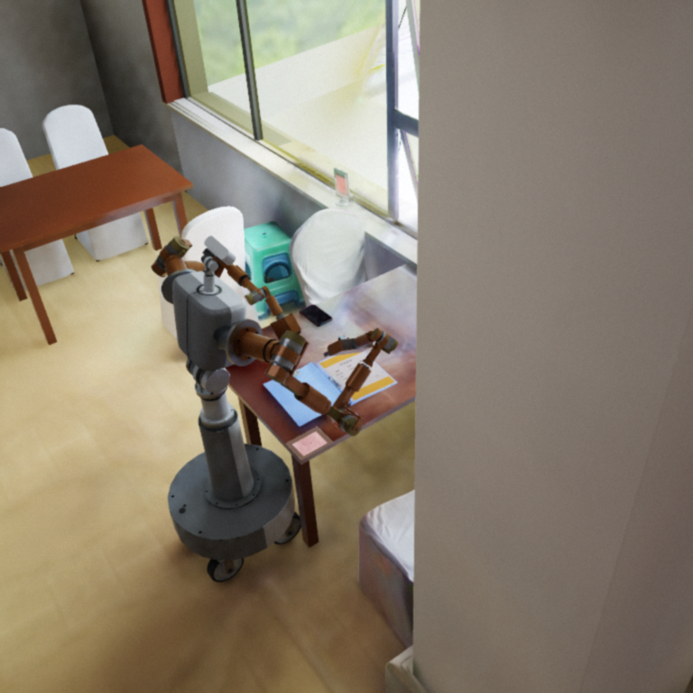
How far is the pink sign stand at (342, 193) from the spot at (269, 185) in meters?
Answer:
0.80 m
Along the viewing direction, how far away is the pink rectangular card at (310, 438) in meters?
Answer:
2.92 m
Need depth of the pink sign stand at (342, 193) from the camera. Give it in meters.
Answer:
4.31 m
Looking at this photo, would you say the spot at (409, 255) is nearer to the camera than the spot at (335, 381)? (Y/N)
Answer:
N
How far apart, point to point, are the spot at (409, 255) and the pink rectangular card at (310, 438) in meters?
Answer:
1.33 m
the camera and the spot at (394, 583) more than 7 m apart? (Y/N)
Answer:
N
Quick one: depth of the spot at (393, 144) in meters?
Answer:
3.84 m
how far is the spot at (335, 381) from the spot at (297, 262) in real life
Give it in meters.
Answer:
0.95 m
